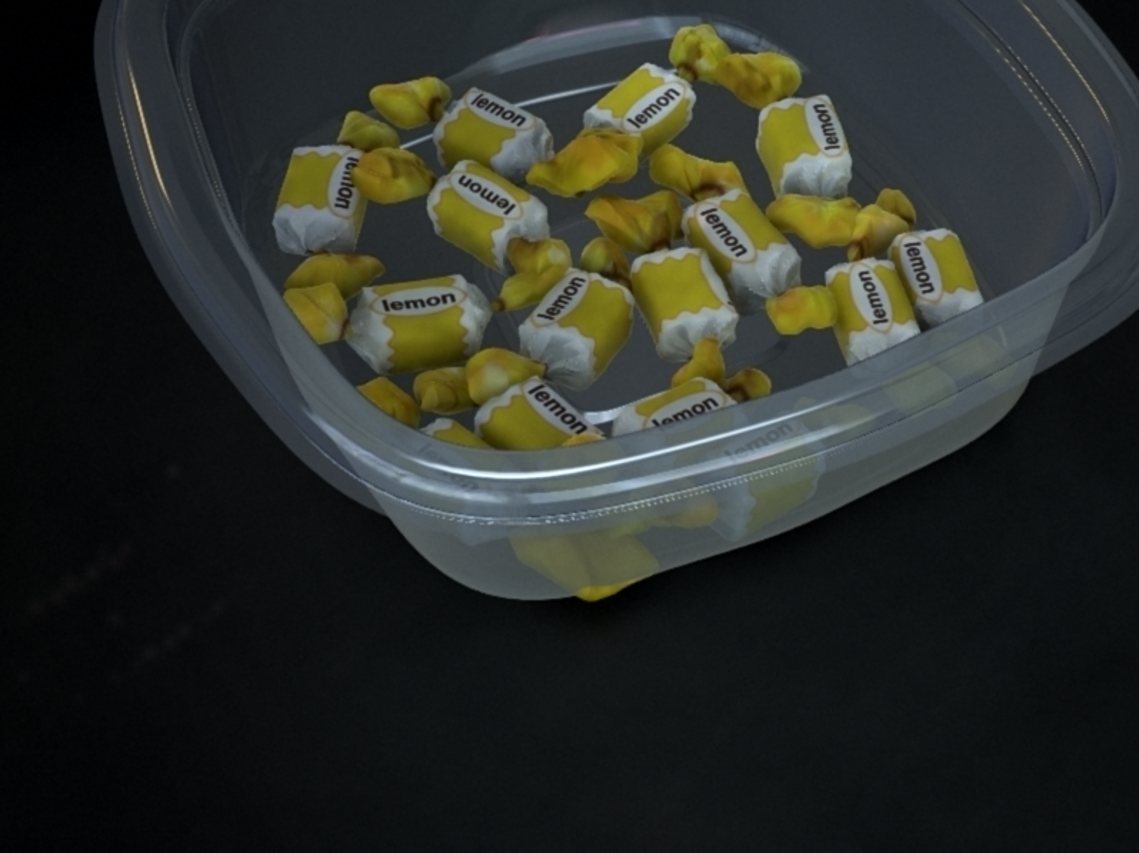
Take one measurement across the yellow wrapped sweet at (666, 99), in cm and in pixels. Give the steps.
Physical span ≈ 1.5 cm
Edge pixels: (640, 68), (688, 124)
Apparent span = √((688 - 640)² + (124 - 68)²) = 74 px
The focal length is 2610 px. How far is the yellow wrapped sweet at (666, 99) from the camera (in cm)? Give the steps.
Depth = focal length · physical span / apparent span = 2610 · 1.5 / 74 = 52.9 cm
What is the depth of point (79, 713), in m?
0.433
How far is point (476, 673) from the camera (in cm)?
44.2
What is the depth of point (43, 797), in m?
0.422
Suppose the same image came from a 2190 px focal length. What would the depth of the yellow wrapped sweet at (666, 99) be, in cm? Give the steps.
Depth = focal length · physical span / apparent span = 2190 · 1.5 / 74 = 44.4 cm
